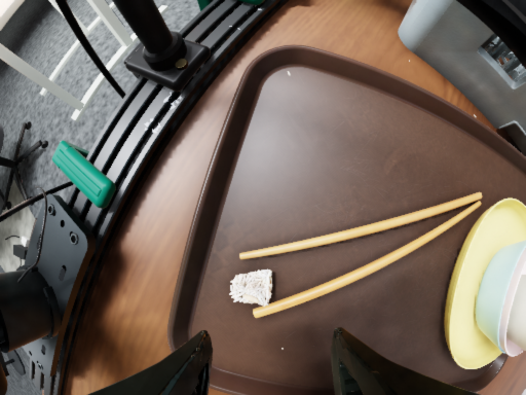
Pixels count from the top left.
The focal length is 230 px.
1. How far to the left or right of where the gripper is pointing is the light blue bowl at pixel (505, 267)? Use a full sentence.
The arm's lateral step to align the jaws with the light blue bowl at pixel (505, 267) is 21.3 centimetres right.
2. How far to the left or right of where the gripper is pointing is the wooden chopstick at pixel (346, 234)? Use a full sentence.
The arm's lateral step to align the jaws with the wooden chopstick at pixel (346, 234) is 5.8 centimetres right.
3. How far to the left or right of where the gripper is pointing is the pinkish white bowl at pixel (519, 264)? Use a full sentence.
The arm's lateral step to align the jaws with the pinkish white bowl at pixel (519, 264) is 21.5 centimetres right.
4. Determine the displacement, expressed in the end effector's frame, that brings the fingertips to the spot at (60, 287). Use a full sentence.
In the gripper's frame, the offset from the fingertips to the spot at (60, 287) is 16.8 centimetres left, 2.1 centimetres down and 4.5 centimetres forward.
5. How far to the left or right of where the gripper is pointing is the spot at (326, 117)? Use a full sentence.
The arm's lateral step to align the jaws with the spot at (326, 117) is 4.9 centimetres right.
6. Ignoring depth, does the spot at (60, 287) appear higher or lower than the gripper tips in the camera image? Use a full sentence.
In the camera image, the spot at (60, 287) appears higher than the gripper tips.
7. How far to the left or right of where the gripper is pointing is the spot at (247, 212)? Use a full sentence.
The arm's lateral step to align the jaws with the spot at (247, 212) is 1.5 centimetres left.
